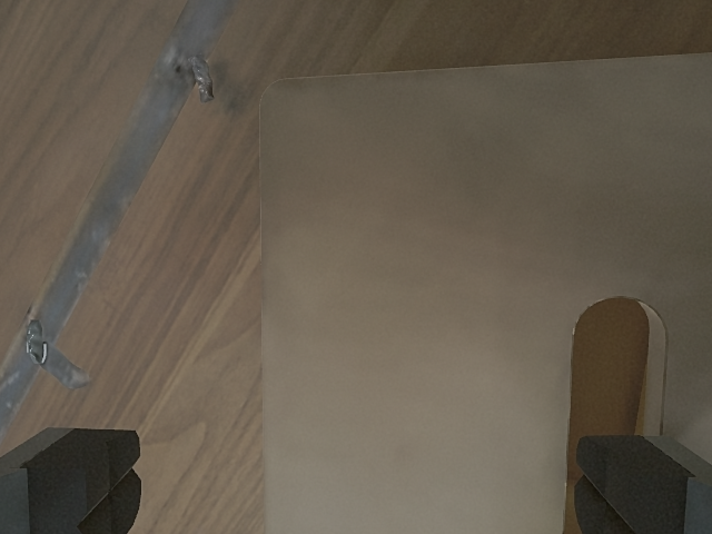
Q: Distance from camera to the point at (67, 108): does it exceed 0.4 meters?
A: Nope
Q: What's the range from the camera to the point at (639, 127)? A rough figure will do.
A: 0.09 meters
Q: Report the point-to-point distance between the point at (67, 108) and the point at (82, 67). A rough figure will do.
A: 0.02 meters
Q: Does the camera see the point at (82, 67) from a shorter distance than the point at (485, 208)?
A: Nope
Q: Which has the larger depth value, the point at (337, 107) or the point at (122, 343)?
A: The point at (122, 343)
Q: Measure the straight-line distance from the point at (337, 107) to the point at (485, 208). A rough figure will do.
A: 0.04 meters
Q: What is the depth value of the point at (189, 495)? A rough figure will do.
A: 0.26 meters
